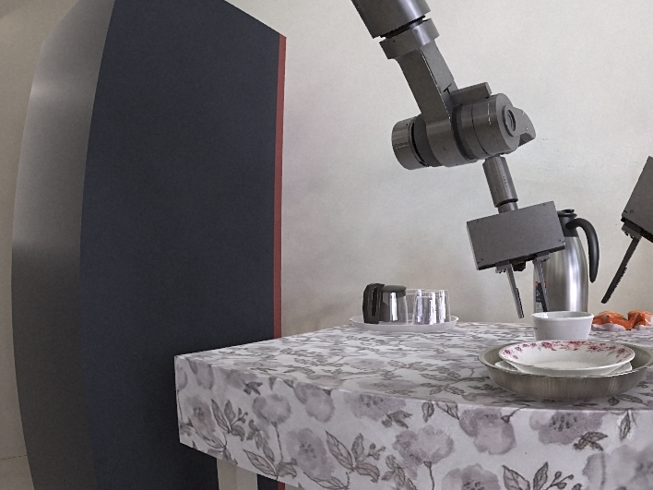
Say whether the shallow metal dish at pixel (564, 384) sits closer to the lens than the point at (108, 338) does. Answer: Yes.
Relative to the camera, is the glass teapot at pixel (382, 314) nearer than the point at (523, 220)? Answer: No.
Depth check: is the point at (145, 30) in front of the round tray at pixel (429, 328) from the camera's point of view? Answer: Yes.
Estimate how far from the lens the point at (444, 375) is. A rough figure will do. Answer: 56 cm.
depth from camera for the point at (53, 47)
A rough figure will do. Answer: 95 cm.
When you look at this picture and think about how far things are from the camera, which would you say is nearer, the point at (31, 120) or the point at (189, 384)? Answer: The point at (189, 384).
